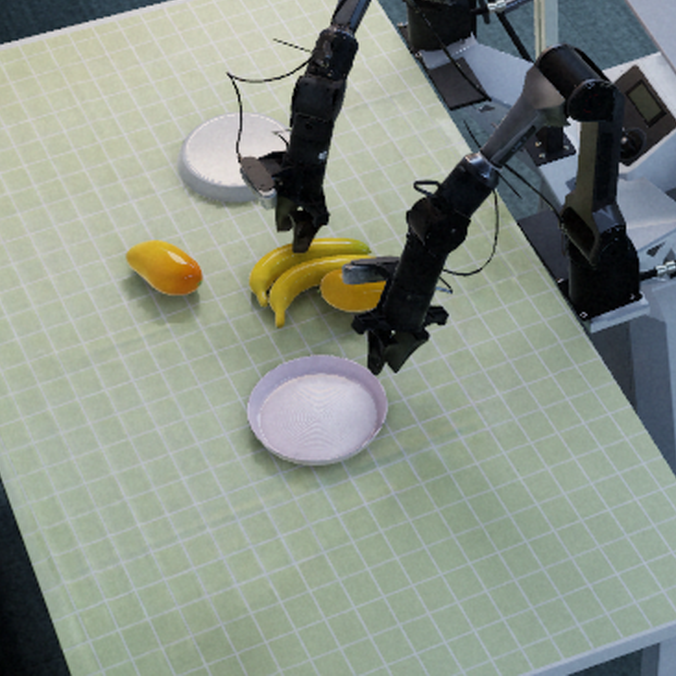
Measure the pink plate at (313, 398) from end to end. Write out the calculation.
Real size ≈ 18.5 cm
Edges: (247, 410), (387, 410)
Apparent size = 387 - 247 = 140 px
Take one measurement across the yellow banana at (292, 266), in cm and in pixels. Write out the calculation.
Real size ≈ 15.8 cm
Edges: (250, 288), (348, 238)
Apparent size = √((348 - 250)² + (288 - 238)²) = 110 px
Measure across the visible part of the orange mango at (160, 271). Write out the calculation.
Real size ≈ 6.4 cm
Edges: (149, 284), (180, 249)
Apparent size = √((180 - 149)² + (284 - 249)²) = 47 px
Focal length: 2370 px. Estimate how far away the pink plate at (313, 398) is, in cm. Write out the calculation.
Depth = focal length · real size / apparent size = 2370 · 18.5 / 140 = 313.2 cm
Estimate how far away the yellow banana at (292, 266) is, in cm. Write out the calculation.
Depth = focal length · real size / apparent size = 2370 · 15.8 / 110 = 340.4 cm
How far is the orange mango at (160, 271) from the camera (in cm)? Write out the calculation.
Depth = focal length · real size / apparent size = 2370 · 6.4 / 47 = 322.7 cm
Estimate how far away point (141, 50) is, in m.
3.689
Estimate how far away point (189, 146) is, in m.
3.492
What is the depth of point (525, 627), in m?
2.885
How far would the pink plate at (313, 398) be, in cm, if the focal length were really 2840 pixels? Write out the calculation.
Depth = focal length · real size / apparent size = 2840 · 18.5 / 140 = 375.3 cm
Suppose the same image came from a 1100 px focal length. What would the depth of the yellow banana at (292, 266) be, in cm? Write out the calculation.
Depth = focal length · real size / apparent size = 1100 · 15.8 / 110 = 158.0 cm
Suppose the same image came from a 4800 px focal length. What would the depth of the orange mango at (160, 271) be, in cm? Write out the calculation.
Depth = focal length · real size / apparent size = 4800 · 6.4 / 47 = 653.6 cm
